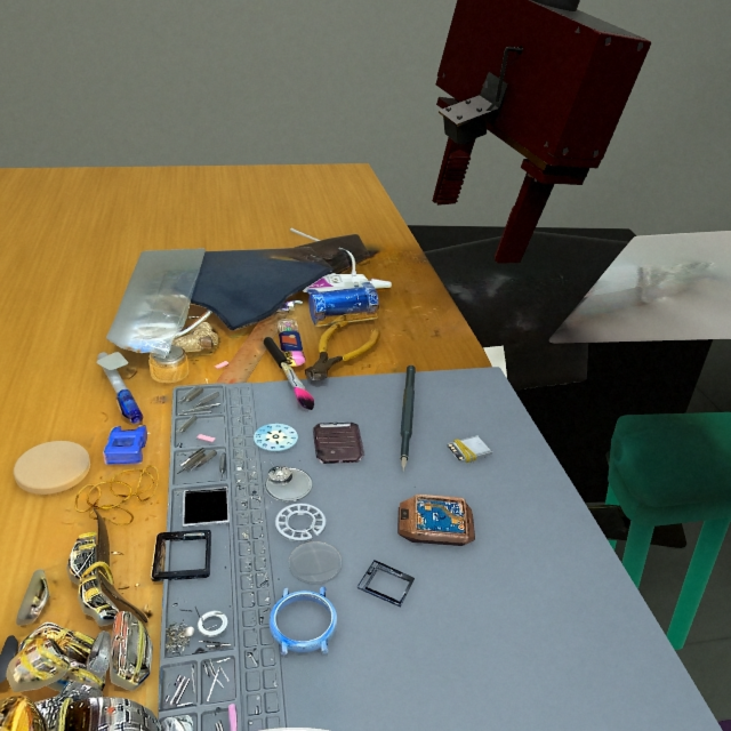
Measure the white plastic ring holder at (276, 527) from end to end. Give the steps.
Actual size ≈ 3.6 cm
Edges: (275, 522), (325, 522)
Size in the image = 325 − 275 = 50 px
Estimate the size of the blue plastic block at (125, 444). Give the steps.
Actual size ≈ 3.0 cm
Edges: (107, 444), (145, 444)
Size in the image = 145 − 107 = 38 px
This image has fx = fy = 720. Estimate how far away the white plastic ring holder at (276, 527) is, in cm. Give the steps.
Depth = focal length × actual size / size in the image = 720 × 3.6 / 50 = 51.8 cm
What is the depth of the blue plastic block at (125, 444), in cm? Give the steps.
Depth = focal length × actual size / size in the image = 720 × 3.0 / 38 = 56.8 cm
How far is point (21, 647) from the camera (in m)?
0.403
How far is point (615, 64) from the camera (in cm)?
44.3
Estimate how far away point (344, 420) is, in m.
0.631
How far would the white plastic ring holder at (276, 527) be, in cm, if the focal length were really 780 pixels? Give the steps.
Depth = focal length × actual size / size in the image = 780 × 3.6 / 50 = 56.2 cm
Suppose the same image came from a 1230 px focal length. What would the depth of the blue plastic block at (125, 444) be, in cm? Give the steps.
Depth = focal length × actual size / size in the image = 1230 × 3.0 / 38 = 97.1 cm
